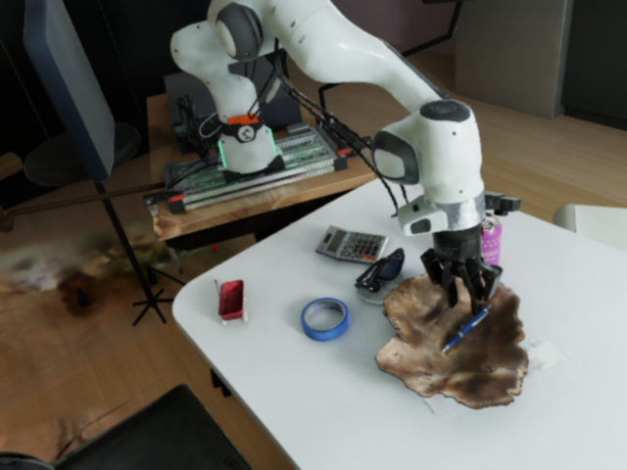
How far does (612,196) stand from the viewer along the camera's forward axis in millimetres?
2400

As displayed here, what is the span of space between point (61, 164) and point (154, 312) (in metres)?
0.813

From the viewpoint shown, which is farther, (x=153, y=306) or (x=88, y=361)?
(x=153, y=306)

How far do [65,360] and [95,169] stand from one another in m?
1.028

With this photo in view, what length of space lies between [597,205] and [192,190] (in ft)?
6.236

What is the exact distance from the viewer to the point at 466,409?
0.797m

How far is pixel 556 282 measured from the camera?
987mm

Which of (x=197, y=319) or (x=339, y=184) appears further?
(x=339, y=184)

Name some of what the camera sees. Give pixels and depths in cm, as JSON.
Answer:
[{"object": "red toy wagon", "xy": [227, 298], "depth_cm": 106.5}, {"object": "pen", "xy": [458, 335], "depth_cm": 89.0}, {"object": "silver calculator", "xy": [342, 239], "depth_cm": 117.9}, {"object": "blue tape roll", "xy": [310, 308], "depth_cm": 100.7}, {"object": "dark glasses", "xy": [396, 260], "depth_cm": 106.9}]

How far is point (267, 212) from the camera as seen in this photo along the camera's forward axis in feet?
4.595

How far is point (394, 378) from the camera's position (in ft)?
2.840

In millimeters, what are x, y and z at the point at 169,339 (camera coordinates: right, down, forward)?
(-585, 425, 2089)

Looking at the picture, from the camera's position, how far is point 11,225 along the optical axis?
1.070 metres

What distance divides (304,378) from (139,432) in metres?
0.458

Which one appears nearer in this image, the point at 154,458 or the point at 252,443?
the point at 154,458

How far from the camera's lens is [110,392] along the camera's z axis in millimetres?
1911

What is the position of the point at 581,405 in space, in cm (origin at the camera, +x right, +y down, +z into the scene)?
(40.3, 25.7, 77.2)

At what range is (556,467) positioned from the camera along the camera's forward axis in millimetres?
704
